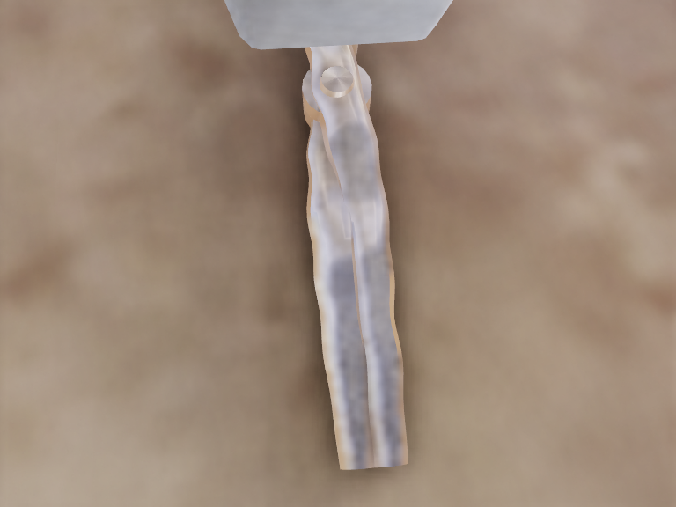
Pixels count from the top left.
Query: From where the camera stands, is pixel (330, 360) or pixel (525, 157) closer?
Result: Pixel (330, 360).
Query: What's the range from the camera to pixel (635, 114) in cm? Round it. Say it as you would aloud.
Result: Fifteen centimetres.
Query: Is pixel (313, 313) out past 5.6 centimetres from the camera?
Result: Yes.
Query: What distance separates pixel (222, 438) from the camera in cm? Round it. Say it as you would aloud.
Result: Eleven centimetres.
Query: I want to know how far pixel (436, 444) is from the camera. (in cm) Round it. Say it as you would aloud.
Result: Twelve centimetres.
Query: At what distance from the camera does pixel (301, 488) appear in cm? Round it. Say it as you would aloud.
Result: Eleven centimetres.
